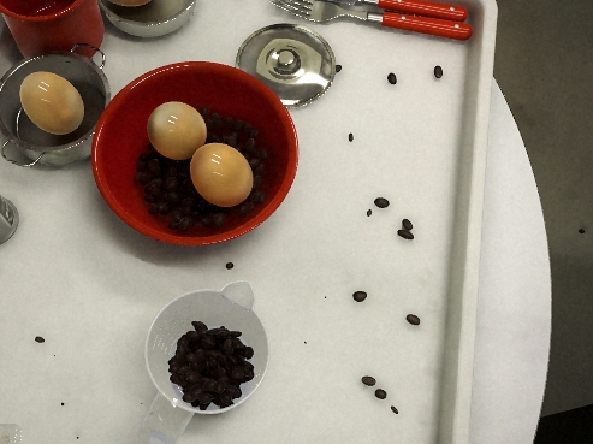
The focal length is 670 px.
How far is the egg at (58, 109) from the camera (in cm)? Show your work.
Real size: about 5.8 cm
Edge pixels: (26, 77), (76, 128)
Size in the image = sqrt((76 - 26)^2 + (128 - 77)^2) = 71 px
Distance = focal length * real size / size in the image = 670 * 5.8 / 71 = 54.7 cm
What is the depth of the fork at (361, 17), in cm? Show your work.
Real size: about 18.2 cm
Edge pixels: (279, 2), (470, 37)
Size in the image = sqrt((470 - 279)^2 + (37 - 2)^2) = 194 px
Distance = focal length * real size / size in the image = 670 * 18.2 / 194 = 62.9 cm
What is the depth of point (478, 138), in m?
0.573
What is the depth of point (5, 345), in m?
0.529
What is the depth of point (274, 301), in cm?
54.5
